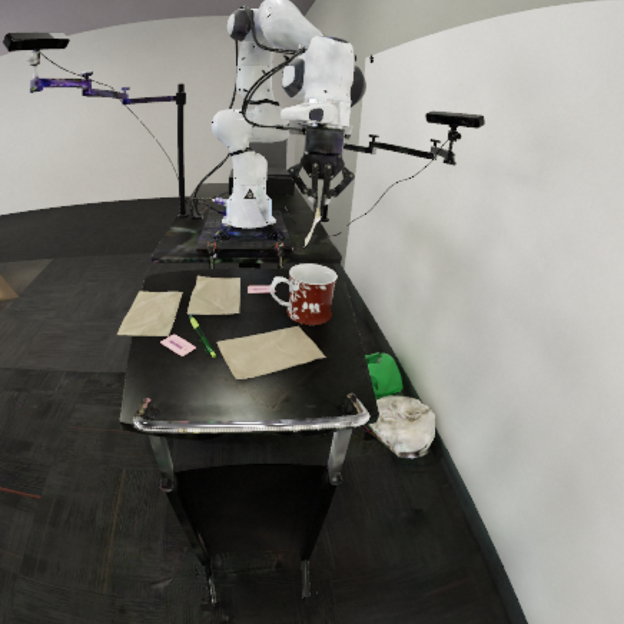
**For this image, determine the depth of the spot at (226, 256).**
Somewhere near 39.6 in.

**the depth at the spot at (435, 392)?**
Looks like 61.9 in.

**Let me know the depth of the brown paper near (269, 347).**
23.8 in or so.

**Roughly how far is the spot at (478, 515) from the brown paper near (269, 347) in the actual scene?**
That's roughly 48.1 in.

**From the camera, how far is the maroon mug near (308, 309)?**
Its depth is about 26.2 in.

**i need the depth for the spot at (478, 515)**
It's about 45.0 in away.

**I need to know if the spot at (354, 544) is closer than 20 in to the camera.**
Nope

